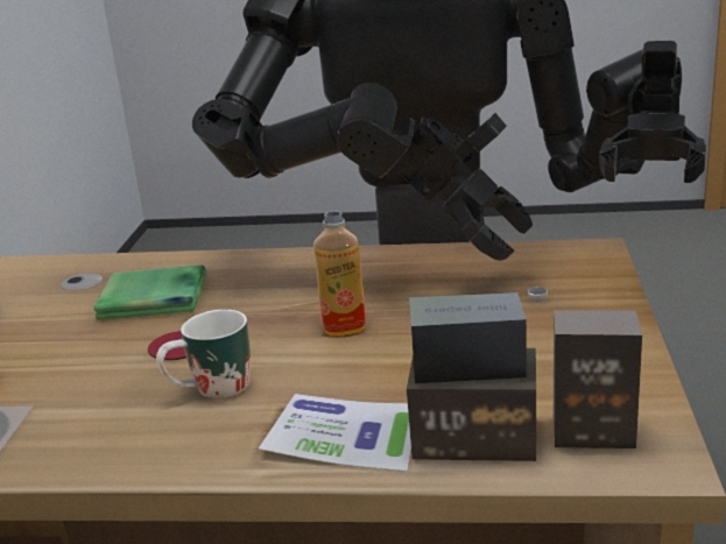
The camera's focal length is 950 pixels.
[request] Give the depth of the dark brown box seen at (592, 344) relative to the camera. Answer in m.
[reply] From where the picture was taken, the dark brown box seen at (592, 344) is about 1.08 m away.
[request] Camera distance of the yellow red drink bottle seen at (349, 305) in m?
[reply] Relative to the camera, the yellow red drink bottle seen at (349, 305) sits at a depth of 1.43 m.
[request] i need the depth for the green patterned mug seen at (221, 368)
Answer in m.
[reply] The photo places the green patterned mug seen at (221, 368) at a depth of 1.29 m.
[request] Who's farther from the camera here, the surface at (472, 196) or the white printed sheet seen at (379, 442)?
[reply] Between the surface at (472, 196) and the white printed sheet seen at (379, 442), the one lying at greater depth is the surface at (472, 196).
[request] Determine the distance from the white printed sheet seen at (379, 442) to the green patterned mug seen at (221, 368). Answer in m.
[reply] The distance from the white printed sheet seen at (379, 442) to the green patterned mug seen at (221, 368) is 0.25 m.
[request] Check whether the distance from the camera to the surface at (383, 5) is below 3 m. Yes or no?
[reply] Yes
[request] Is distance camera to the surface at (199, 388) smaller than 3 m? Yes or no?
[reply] Yes
